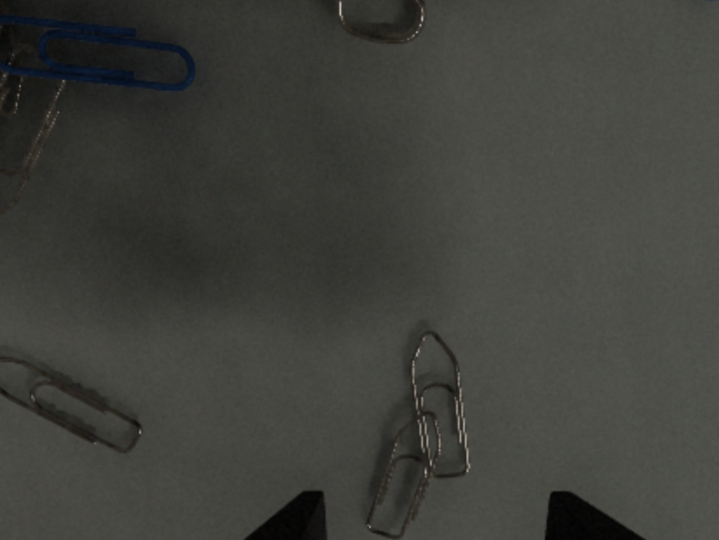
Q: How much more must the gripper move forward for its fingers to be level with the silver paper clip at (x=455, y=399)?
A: 29 millimetres ahead.
